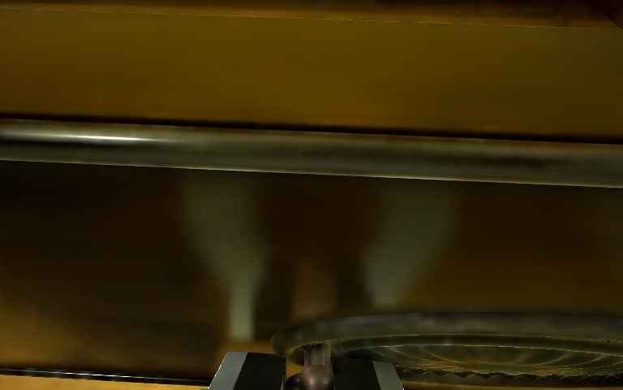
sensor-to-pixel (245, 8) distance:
0.300 m
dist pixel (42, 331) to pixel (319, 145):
0.095 m
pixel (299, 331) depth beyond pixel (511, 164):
0.041 m
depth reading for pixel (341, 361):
0.078 m
